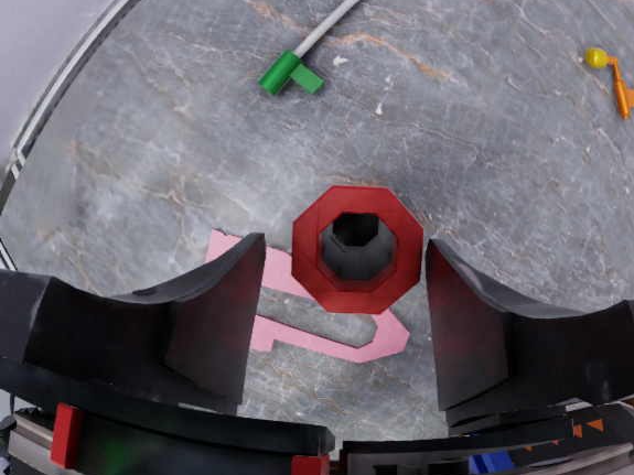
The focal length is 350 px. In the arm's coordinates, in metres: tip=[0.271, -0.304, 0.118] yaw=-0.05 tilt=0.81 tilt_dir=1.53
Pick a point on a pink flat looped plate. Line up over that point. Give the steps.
Pink flat looped plate: at (387, 324)
Where the gripper would land: (348, 213)
Error right in the image ≈ 0.033 m
Error up in the image ≈ -0.083 m
Image right, in the arm's axes = (cos(yaw), sin(yaw)) = (cos(-0.05), sin(-0.05)) = (0.999, -0.050)
Image up, in the arm's axes = (-sin(yaw), cos(yaw)) = (0.050, 0.999)
Move = error right * image right + error up * image up = 0.033 * (0.999, -0.050) + (-0.083) * (0.050, 0.999) = (0.029, -0.085) m
New position = tip + move = (0.271, -0.304) + (0.029, -0.085) = (0.300, -0.389) m
Distance to move = sqrt(0.029^2 + (-0.085)^2) = 0.090 m
Lined up before the move (within 0.02 m)? 0.090 >= 0.02, so no
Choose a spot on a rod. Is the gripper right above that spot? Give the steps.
Rod: at (277, 72)
Where the gripper would land: (348, 213)
Error right in the image ≈ -0.052 m
Error up in the image ≈ 0.099 m
Image right, in the arm's axes = (cos(yaw), sin(yaw)) = (cos(-0.05), sin(-0.05)) = (0.999, -0.050)
Image up, in the arm's axes = (-sin(yaw), cos(yaw)) = (0.050, 0.999)
Move = error right * image right + error up * image up = -0.052 * (0.999, -0.050) + 0.099 * (0.050, 0.999) = (-0.047, 0.102) m
New position = tip + move = (0.271, -0.304) + (-0.047, 0.102) = (0.224, -0.202) m
Distance to move = sqrt((-0.047)^2 + 0.102^2) = 0.112 m
Lined up (within 0.02 m)? 0.112 >= 0.02, so no
